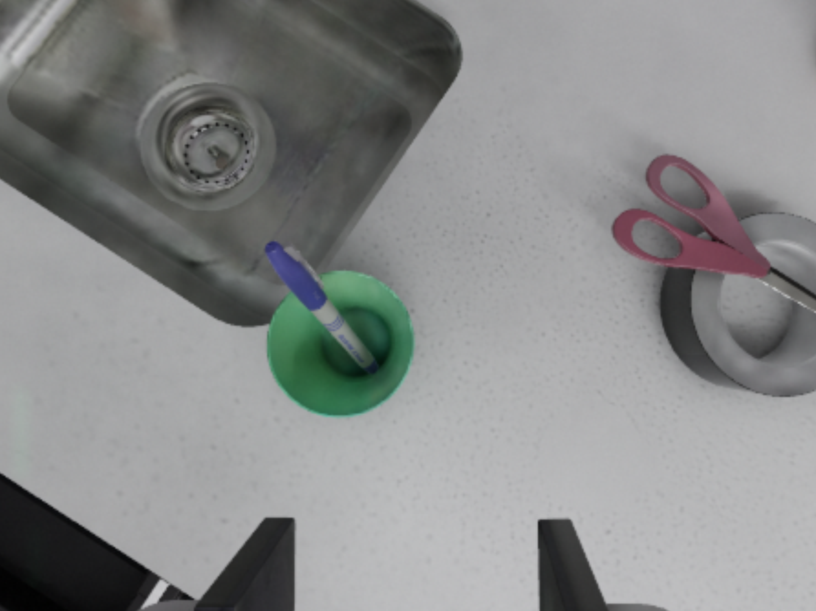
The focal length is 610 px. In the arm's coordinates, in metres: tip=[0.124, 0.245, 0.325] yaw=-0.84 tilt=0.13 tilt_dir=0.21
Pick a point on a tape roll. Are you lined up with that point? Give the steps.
Tape roll: at (699, 300)
Spot straight below the gripper: (419, 409)
Gap right in the image ≈ 0.171 m
Gap up in the image ≈ 0.071 m
Image right, in the arm's axes = (cos(yaw), sin(yaw)) = (cos(-0.84), sin(-0.84)) = (0.667, -0.745)
Image up, in the arm's axes = (-sin(yaw), cos(yaw)) = (0.745, 0.667)
Move = gap right × image right + gap up × image up = 0.171 × (0.667, -0.745) + 0.071 × (0.745, 0.667) = (0.167, -0.080) m
Target = tip + move = (0.124, 0.245) + (0.167, -0.080) = (0.291, 0.165) m
Distance to move = √(0.167² + (-0.080)²) = 0.185 m
Lined up (within 0.02 m)? 0.185 ≥ 0.02, so no
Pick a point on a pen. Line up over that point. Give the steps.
Pen: at (343, 330)
Spot straight below the gripper: (419, 409)
Gap right in the image ≈ -0.044 m
Gap up in the image ≈ 0.051 m
Image right, in the arm's axes = (cos(yaw), sin(yaw)) = (cos(-0.84), sin(-0.84)) = (0.667, -0.745)
Image up, in the arm's axes = (-sin(yaw), cos(yaw)) = (0.745, 0.667)
Move = gap right × image right + gap up × image up = -0.044 × (0.667, -0.745) + 0.051 × (0.745, 0.667) = (0.009, 0.067) m
Target = tip + move = (0.124, 0.245) + (0.009, 0.067) = (0.133, 0.312) m
Distance to move = √(0.009² + 0.067²) = 0.068 m
Lined up to begin with (within 0.02 m)? 0.068 ≥ 0.02, so no
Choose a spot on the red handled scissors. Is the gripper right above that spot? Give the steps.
Red handled scissors: at (734, 255)
Spot straight below the gripper: (419, 409)
Gap right in the image ≈ 0.191 m
Gap up in the image ≈ 0.098 m
Image right, in the arm's axes = (cos(yaw), sin(yaw)) = (cos(-0.84), sin(-0.84)) = (0.667, -0.745)
Image up, in the arm's axes = (-sin(yaw), cos(yaw)) = (0.745, 0.667)
Move = gap right × image right + gap up × image up = 0.191 × (0.667, -0.745) + 0.098 × (0.745, 0.667) = (0.200, -0.077) m
Target = tip + move = (0.124, 0.245) + (0.200, -0.077) = (0.324, 0.168) m
Distance to move = √(0.200² + (-0.077)²) = 0.214 m
Lined up (within 0.02 m)? 0.214 ≥ 0.02, so no
